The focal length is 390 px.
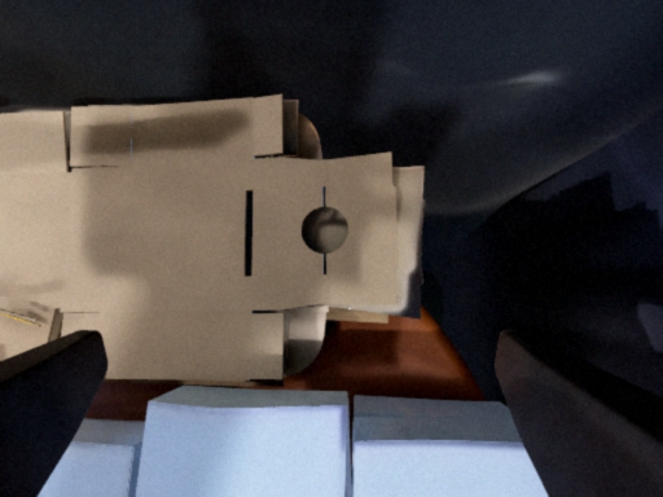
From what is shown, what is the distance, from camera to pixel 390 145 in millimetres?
350

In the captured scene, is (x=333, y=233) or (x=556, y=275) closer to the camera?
(x=333, y=233)

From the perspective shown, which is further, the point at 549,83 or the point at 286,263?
the point at 549,83

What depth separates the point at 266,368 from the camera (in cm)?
17.2

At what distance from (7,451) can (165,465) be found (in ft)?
0.299

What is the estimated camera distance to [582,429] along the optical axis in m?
0.060

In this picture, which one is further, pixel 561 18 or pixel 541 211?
pixel 541 211

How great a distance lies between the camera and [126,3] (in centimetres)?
19.0

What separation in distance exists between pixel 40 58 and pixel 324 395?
0.250 m

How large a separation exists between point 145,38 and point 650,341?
40.2 centimetres

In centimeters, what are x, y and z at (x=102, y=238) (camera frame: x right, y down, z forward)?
(-11.2, -0.5, 19.1)

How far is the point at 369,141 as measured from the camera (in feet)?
1.128

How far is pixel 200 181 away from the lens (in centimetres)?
19.0

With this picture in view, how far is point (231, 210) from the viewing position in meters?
0.186

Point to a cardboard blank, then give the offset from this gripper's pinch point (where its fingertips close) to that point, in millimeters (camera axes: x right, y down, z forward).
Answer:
[181, 289], offset (-63, -4, 96)

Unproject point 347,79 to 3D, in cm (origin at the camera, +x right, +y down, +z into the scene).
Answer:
(1.0, -10.5, 24.4)

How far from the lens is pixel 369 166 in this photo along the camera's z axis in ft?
0.587

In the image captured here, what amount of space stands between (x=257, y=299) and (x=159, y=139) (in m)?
0.094
